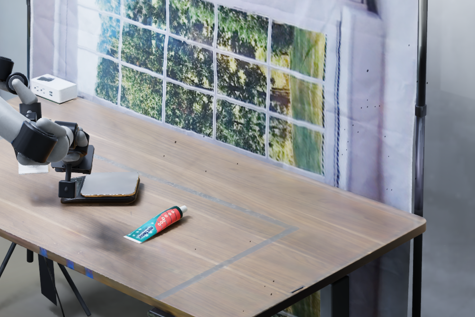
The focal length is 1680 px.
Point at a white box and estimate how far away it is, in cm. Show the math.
Pixel: (61, 93)
Edge pixels: (29, 80), (76, 97)
Span in pixels = √((76 - 29)² + (97 - 80)²) = 50 px
Physical span ≈ 15.8 cm
Depth = focal length × physical span / span in pixels = 1680 × 15.8 / 50 = 530.9 cm
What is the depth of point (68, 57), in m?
5.124
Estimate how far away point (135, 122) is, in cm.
490.0
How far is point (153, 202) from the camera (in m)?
4.399
